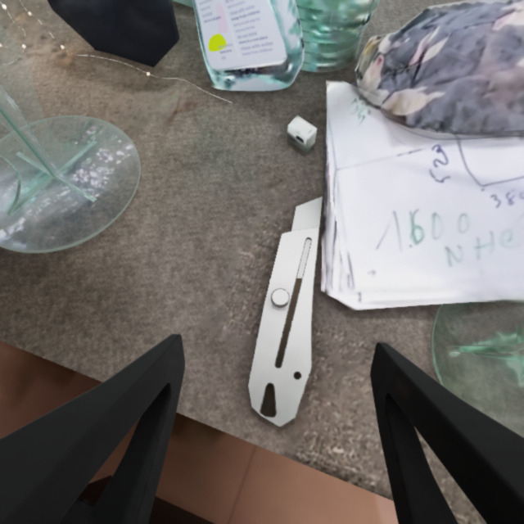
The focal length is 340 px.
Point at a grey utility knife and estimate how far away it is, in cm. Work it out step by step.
Location: (292, 291)
Opposite edges: (270, 421), (314, 199)
Apparent span = √((314 − 270)² + (421 − 199)²) = 226 px
True span ≈ 17.4 cm
Depth = focal length × true span ÷ apparent span = 340 × 17.4 ÷ 226 = 26.2 cm
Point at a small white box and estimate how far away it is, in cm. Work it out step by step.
Location: (305, 130)
Opposite edges: (288, 124), (314, 142)
Apparent span = √((314 − 288)² + (142 − 124)²) = 32 px
True span ≈ 2.9 cm
Depth = focal length × true span ÷ apparent span = 340 × 2.9 ÷ 32 = 30.8 cm
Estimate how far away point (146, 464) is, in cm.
8.6
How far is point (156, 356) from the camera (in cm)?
8.8
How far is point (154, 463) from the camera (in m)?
0.087
